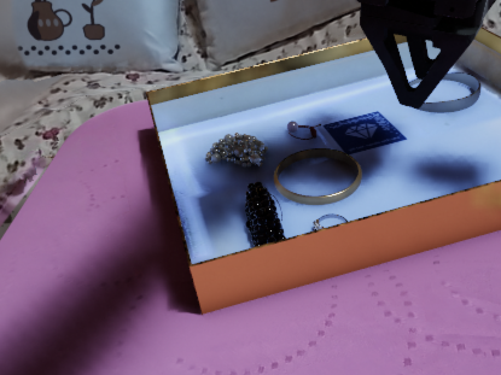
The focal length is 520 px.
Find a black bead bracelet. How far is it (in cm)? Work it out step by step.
Pixel: (264, 226)
Edges: (247, 217), (276, 208)
Apparent size = √((276 - 247)² + (217 - 208)²) = 30 px
Physical size ≈ 2.0 cm
Depth = focal length × physical size / apparent size = 520 × 2.0 / 30 = 34.7 cm
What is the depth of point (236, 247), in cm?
35.1
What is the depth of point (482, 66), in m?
0.48
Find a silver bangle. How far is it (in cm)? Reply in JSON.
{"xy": [443, 106], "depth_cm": 43.8}
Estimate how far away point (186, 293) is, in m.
0.33
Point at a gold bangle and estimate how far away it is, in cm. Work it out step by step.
Pixel: (306, 199)
Edges: (274, 176), (362, 176)
Apparent size = 362 - 274 = 88 px
Physical size ≈ 6.5 cm
Depth = focal length × physical size / apparent size = 520 × 6.5 / 88 = 38.4 cm
